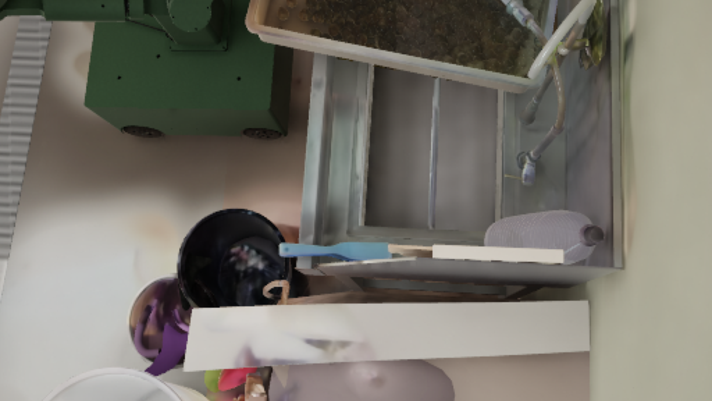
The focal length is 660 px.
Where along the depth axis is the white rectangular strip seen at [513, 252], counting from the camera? The depth is 3.3 feet.
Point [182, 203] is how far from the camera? Looks like 7.3 feet.
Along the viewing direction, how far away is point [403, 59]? That's 4.2 feet.
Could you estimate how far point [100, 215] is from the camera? About 7.3 feet from the camera.
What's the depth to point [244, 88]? It's roughly 6.4 feet from the lens.
